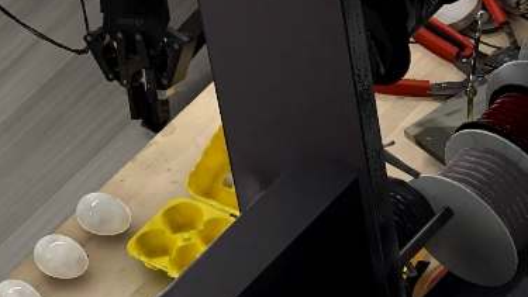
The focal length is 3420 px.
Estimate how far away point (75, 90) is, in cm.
535.4
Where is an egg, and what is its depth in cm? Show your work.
Position in the image: (113, 213)
Endpoints: (76, 213), (129, 213)
Size in pixels = 129 - 76 = 53 px
Physical size ≈ 5.9 cm
Depth = focal length * physical size / size in pixels = 3420 * 5.9 / 53 = 380.7 cm
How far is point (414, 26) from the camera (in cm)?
289.3
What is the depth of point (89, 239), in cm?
377.0
